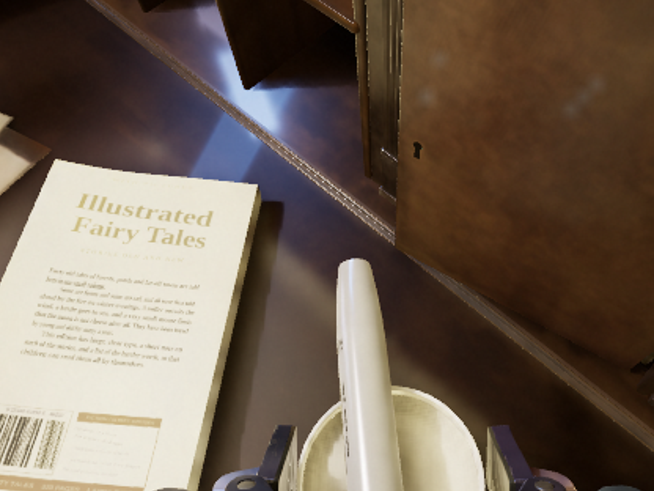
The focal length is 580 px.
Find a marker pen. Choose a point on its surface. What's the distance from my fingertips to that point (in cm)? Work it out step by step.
Where the fingertips would meet: at (391, 442), depth ≈ 21.1 cm
Marker pen: at (367, 417), depth ≈ 17.4 cm
Forward = object depth - fingertip depth = 17.4 - 21.1 = -3.7 cm
Right of the fingertips ≈ -0.8 cm
Down from the fingertips ≈ -2.0 cm
Straight-line distance = √(forward² + right² + down²) = √((-3.7)² + (-0.8)² + (-2.0)²) = 4.3 cm
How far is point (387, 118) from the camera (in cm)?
31.1
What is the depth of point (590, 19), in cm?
16.5
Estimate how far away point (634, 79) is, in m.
0.173
